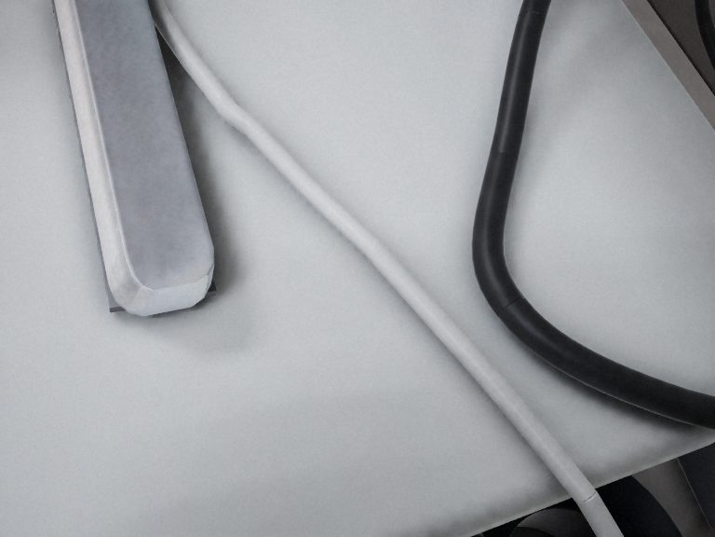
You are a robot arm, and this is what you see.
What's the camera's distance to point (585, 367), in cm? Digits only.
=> 12.9
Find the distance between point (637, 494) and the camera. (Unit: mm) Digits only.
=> 171
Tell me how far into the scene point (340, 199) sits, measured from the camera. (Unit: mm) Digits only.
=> 142
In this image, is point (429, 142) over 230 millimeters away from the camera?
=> No.
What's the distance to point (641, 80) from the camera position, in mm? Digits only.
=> 184
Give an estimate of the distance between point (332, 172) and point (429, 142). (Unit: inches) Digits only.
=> 0.9
